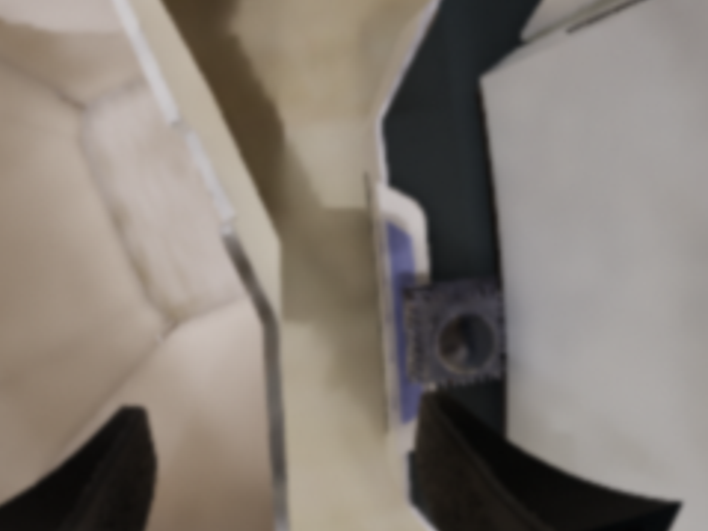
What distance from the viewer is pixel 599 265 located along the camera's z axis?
27.4 cm

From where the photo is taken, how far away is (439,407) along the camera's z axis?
125mm

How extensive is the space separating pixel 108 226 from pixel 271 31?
0.267 m

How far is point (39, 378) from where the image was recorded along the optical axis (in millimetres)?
298

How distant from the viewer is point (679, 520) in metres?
0.215

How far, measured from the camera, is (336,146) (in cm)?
57.2

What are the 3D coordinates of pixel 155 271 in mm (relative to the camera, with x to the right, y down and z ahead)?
(-202, 9, 552)

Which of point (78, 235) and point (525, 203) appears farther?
point (78, 235)

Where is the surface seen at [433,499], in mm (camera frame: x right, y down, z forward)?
(20, 55, 125)

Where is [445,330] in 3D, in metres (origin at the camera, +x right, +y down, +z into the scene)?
(0.059, 0.042, 0.359)

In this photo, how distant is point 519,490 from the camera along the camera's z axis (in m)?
0.090

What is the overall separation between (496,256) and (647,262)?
172 mm

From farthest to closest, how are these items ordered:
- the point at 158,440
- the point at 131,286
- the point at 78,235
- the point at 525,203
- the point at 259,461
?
the point at 131,286 → the point at 78,235 → the point at 525,203 → the point at 158,440 → the point at 259,461

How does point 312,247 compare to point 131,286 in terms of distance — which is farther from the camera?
point 312,247

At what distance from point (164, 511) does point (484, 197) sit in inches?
12.44

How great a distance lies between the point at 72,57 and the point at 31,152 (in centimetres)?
9.2

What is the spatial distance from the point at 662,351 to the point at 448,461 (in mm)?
166

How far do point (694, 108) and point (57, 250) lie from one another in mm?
422

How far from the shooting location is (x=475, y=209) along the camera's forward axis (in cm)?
40.6

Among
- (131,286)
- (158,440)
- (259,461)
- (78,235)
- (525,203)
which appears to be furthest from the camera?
(131,286)

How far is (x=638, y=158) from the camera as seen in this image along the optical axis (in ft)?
0.760

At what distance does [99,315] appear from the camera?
1.400 feet
